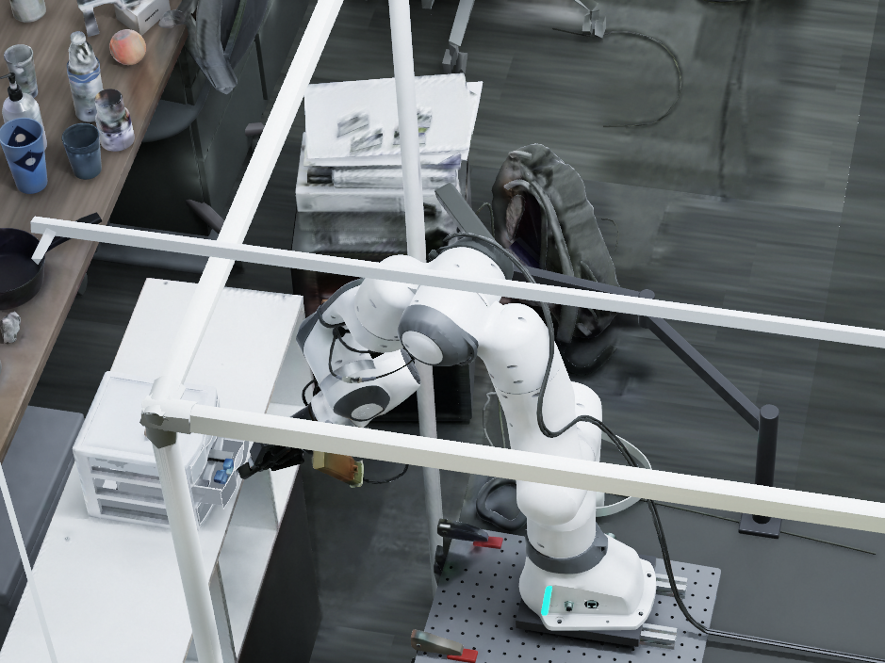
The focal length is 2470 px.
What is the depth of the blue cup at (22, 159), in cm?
490.8
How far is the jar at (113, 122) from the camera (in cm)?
502.0
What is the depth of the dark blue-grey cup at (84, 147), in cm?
472.3
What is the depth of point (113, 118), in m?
4.821
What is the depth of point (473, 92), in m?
5.200
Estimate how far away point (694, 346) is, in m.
5.544
